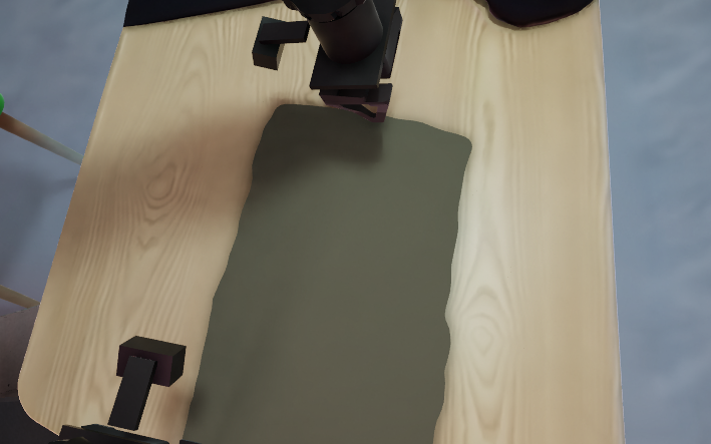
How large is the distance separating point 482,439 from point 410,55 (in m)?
0.431

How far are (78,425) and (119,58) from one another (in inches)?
16.88

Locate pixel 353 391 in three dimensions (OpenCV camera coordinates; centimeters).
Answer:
(-0.2, 16.2, 46.7)

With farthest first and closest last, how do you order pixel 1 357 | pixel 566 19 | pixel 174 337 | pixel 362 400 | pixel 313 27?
pixel 1 357 > pixel 566 19 > pixel 174 337 > pixel 362 400 > pixel 313 27

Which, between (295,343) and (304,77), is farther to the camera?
(304,77)

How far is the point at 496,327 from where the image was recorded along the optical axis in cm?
49.0

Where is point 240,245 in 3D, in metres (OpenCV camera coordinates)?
(-0.123, 0.025, 0.517)

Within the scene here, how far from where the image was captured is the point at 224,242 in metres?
0.531

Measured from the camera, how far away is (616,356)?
47.7 centimetres

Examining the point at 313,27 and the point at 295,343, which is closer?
the point at 313,27

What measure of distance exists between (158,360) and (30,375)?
0.240 meters

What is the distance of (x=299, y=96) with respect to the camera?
0.583 m

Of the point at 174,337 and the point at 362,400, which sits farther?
the point at 174,337

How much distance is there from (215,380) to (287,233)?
6.41 inches

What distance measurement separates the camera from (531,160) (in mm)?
544

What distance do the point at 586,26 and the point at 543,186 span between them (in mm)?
221

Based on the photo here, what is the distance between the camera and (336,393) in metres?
0.467

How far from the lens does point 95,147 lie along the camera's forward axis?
1.885 ft

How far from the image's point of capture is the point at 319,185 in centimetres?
53.4

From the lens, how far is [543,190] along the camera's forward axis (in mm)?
532

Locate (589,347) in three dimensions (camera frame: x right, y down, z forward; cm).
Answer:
(22.9, 12.3, 48.0)

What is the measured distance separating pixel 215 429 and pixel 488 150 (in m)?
0.406

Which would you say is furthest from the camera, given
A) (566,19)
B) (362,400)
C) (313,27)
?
(566,19)
